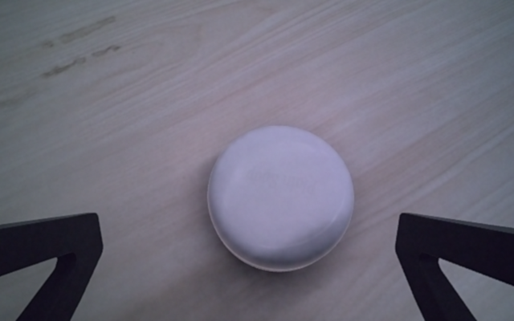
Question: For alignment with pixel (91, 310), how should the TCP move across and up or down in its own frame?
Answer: In the gripper's own frame, pointing the fingers straight at pixel (91, 310) calls for a shift of 2.9 inches to the left and 2.3 inches down.

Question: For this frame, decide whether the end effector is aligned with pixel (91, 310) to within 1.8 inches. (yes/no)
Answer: No

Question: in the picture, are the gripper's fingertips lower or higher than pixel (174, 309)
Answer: In the picture, the gripper's fingertips appear higher than pixel (174, 309).

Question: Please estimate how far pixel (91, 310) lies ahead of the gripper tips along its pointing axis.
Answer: It's 1.0 inches.

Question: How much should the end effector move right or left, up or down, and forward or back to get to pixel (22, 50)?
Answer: Roughly 6.0 inches to the left, 2.4 inches up and 5.0 inches forward.

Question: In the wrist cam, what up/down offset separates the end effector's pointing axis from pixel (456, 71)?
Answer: Approximately 1.9 inches up.

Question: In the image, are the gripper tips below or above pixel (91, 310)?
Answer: The gripper tips appear above pixel (91, 310) in the image.

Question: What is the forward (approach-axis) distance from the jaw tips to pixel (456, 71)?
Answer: Something like 4.7 inches.

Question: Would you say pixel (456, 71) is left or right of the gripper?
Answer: Going by the photo, right.

